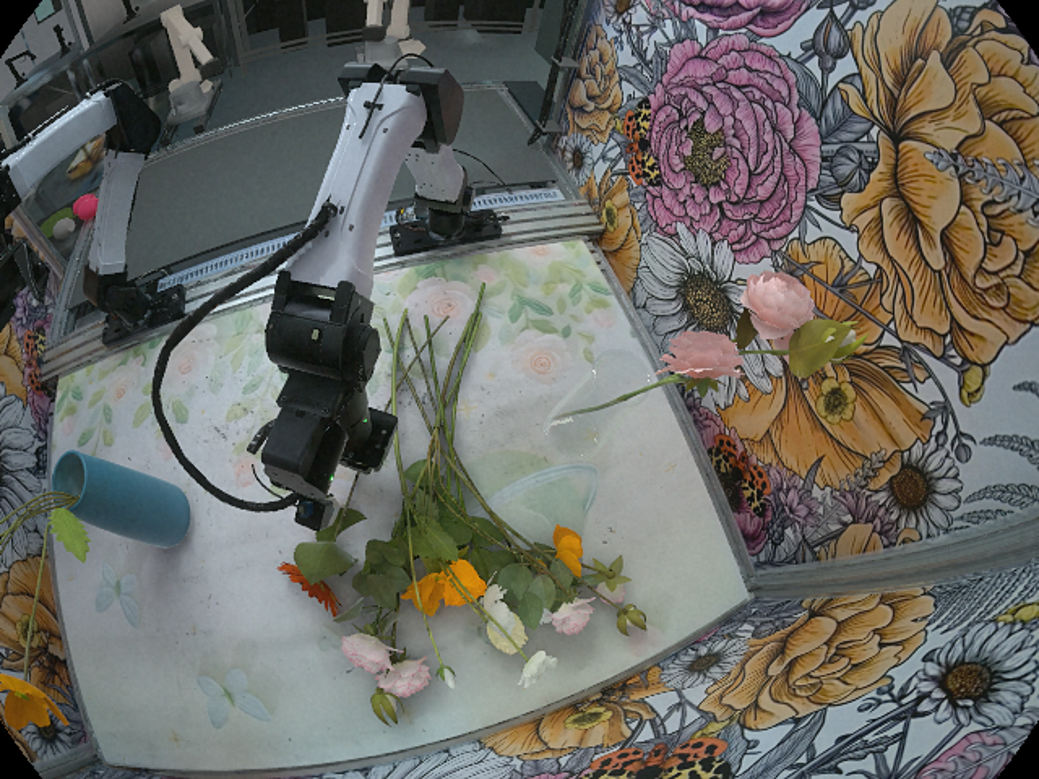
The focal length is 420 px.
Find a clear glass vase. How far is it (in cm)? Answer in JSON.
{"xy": [572, 421], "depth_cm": 49.6}
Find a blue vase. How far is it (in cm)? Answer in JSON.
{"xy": [142, 508], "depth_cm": 34.8}
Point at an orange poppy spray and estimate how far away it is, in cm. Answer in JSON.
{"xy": [62, 518], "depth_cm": 21.7}
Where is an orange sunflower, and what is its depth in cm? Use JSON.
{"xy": [319, 557], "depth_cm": 42.8}
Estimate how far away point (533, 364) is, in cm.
64.8
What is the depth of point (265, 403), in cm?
54.9
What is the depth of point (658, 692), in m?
0.418
